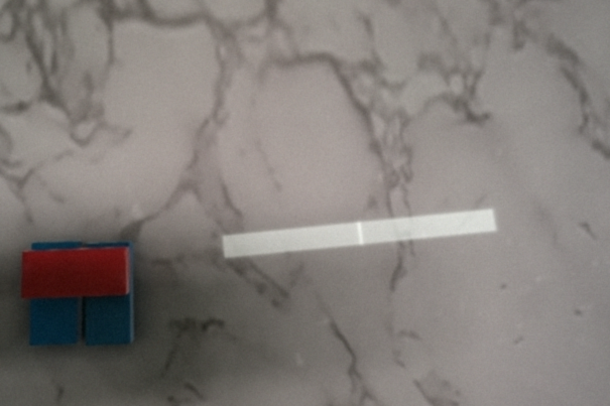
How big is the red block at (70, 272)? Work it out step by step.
Physical span ≈ 4.4 cm
Edge pixels: (22, 274), (129, 270)
Apparent span = √((129 − 22)² + (274 − 270)²) = 107 px
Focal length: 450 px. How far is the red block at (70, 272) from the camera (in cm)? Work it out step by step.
Distance = focal length × physical span / apparent span = 450 × 4.4 / 107 = 18.5 cm
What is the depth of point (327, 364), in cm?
20.0
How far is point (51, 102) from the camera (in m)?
0.209
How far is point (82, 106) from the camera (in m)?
0.209
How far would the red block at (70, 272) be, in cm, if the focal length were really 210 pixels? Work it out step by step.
Distance = focal length × physical span / apparent span = 210 × 4.4 / 107 = 8.6 cm
